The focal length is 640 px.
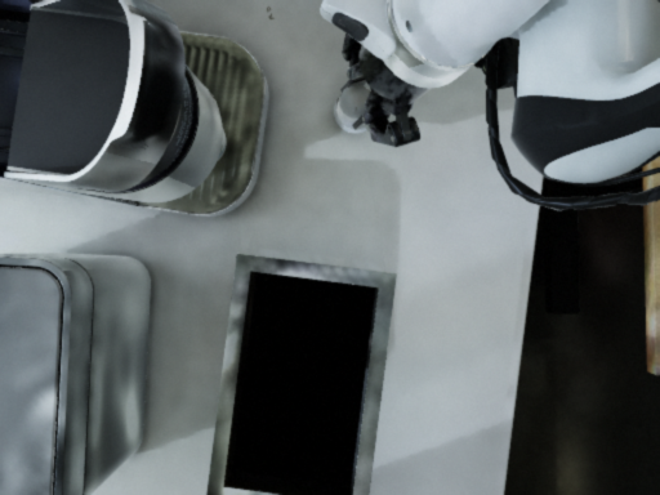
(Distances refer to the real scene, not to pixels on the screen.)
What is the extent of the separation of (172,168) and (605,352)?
1.43 meters

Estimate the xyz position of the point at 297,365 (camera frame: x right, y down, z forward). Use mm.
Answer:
(-54, 193, 1051)

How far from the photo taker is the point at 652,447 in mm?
1594

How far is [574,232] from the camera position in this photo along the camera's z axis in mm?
1476

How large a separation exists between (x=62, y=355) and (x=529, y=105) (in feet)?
1.37

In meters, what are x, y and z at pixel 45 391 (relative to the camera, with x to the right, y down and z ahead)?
(-0.237, 0.120, 0.536)

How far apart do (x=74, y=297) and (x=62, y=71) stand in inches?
7.90

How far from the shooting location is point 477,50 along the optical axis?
0.47 meters

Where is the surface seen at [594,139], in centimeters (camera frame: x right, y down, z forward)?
(16.7, -6.8, 40.4)

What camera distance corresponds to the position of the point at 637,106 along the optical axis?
14.85 inches

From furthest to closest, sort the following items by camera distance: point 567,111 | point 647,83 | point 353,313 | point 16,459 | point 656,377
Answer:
point 656,377, point 353,313, point 16,459, point 567,111, point 647,83

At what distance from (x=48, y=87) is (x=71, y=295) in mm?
188

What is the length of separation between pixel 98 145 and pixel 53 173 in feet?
0.12

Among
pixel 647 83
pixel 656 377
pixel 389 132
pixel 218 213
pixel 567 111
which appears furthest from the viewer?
pixel 656 377

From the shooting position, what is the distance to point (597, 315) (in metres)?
1.60

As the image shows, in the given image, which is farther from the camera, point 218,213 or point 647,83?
point 218,213

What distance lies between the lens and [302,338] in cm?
105.1

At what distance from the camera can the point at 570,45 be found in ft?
1.36

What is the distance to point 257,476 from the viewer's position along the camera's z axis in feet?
2.61

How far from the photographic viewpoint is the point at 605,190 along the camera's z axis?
116.5 cm

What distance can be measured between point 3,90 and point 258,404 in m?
0.72

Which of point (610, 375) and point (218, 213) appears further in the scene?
point (610, 375)

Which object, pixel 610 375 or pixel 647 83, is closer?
pixel 647 83
